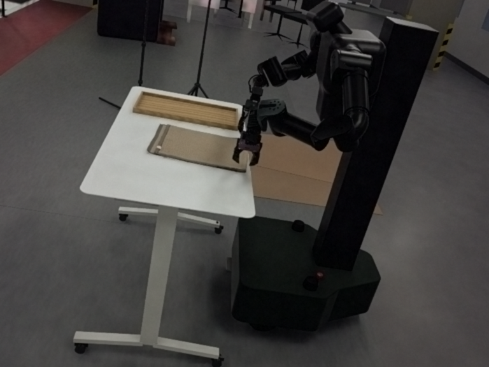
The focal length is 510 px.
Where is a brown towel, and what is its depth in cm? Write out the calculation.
Pixel: (165, 140)
Edges: (153, 138), (247, 157)
Size in pixels = √((247 − 153)² + (157 − 138)²) = 96 px
Real size ≈ 40.7 cm
Depth = focal length × real size ÷ size in pixels = 510 × 40.7 ÷ 96 = 216.2 cm
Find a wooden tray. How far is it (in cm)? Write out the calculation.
Pixel: (169, 116)
Edges: (133, 109), (236, 128)
Size in pixels = √((236 − 133)² + (128 − 109)²) = 105 px
Real size ≈ 49.1 cm
Depth = focal length × real size ÷ size in pixels = 510 × 49.1 ÷ 105 = 238.5 cm
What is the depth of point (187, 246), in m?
2.87
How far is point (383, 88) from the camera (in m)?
2.00
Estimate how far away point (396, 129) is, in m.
2.08
